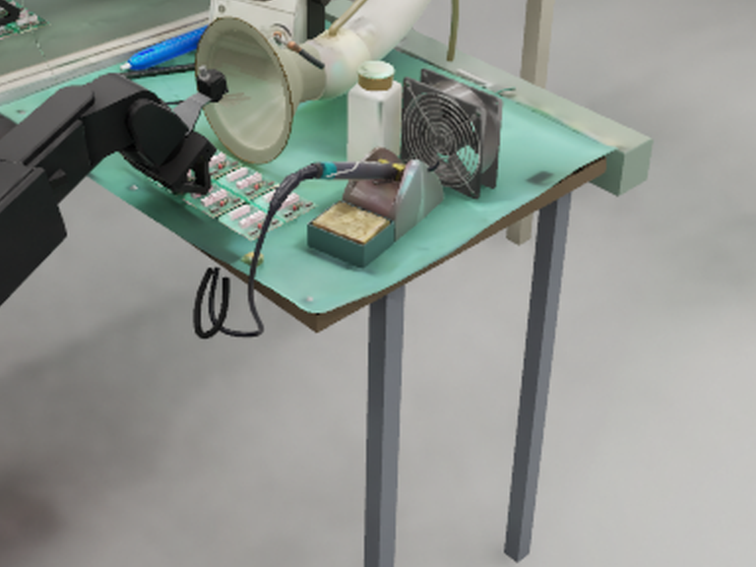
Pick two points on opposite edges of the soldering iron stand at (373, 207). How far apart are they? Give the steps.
True size ≈ 14.8 cm
Opposite edges: (327, 253), (420, 161)
Apparent size = sqrt((420 - 327)^2 + (253 - 161)^2) = 131 px
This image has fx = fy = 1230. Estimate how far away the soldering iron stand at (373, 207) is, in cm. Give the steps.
Depth = focal length * true size / apparent size = 1230 * 14.8 / 131 = 139.0 cm
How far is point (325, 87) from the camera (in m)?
1.550
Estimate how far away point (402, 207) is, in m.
1.384
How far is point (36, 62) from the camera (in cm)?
175.3
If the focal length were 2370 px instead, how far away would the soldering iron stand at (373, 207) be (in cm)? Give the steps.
Depth = focal length * true size / apparent size = 2370 * 14.8 / 131 = 267.8 cm
